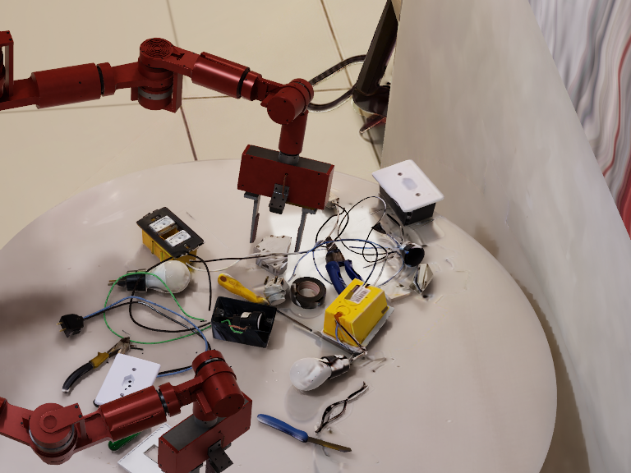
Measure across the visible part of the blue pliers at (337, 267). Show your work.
Real size ≈ 5.2 cm
Endpoints: (327, 273), (351, 260)
Size in pixels = √((351 - 327)² + (273 - 260)²) = 27 px
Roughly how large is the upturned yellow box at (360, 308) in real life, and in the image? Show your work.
Real size ≈ 11.9 cm
Endpoints: (339, 343), (374, 286)
Size in pixels = √((374 - 339)² + (343 - 286)²) = 67 px
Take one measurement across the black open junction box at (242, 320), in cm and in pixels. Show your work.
Real size ≈ 7.6 cm
Endpoints: (238, 343), (246, 301)
Size in pixels = √((246 - 238)² + (343 - 301)²) = 43 px
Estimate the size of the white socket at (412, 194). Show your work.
Real size ≈ 12.1 cm
Endpoints: (391, 165), (428, 217)
Size in pixels = √((428 - 391)² + (217 - 165)²) = 64 px
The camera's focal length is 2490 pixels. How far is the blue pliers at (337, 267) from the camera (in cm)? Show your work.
Distance from the camera = focal length × real size / size in pixels = 2490 × 5.2 / 27 = 479.6 cm
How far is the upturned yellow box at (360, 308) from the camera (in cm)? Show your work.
Distance from the camera = focal length × real size / size in pixels = 2490 × 11.9 / 67 = 442.3 cm
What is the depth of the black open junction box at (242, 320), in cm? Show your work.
Distance from the camera = focal length × real size / size in pixels = 2490 × 7.6 / 43 = 440.1 cm
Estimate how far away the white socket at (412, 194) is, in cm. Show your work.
Distance from the camera = focal length × real size / size in pixels = 2490 × 12.1 / 64 = 470.8 cm
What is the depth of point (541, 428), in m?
4.30
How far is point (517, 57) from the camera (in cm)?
458.2
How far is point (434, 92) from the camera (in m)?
5.19
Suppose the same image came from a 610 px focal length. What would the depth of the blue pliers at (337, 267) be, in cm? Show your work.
Distance from the camera = focal length × real size / size in pixels = 610 × 5.2 / 27 = 117.5 cm
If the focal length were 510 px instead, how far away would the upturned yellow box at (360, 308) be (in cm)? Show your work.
Distance from the camera = focal length × real size / size in pixels = 510 × 11.9 / 67 = 90.6 cm
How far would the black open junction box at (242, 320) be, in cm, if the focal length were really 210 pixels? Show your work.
Distance from the camera = focal length × real size / size in pixels = 210 × 7.6 / 43 = 37.1 cm
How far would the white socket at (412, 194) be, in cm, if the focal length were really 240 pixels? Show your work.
Distance from the camera = focal length × real size / size in pixels = 240 × 12.1 / 64 = 45.4 cm
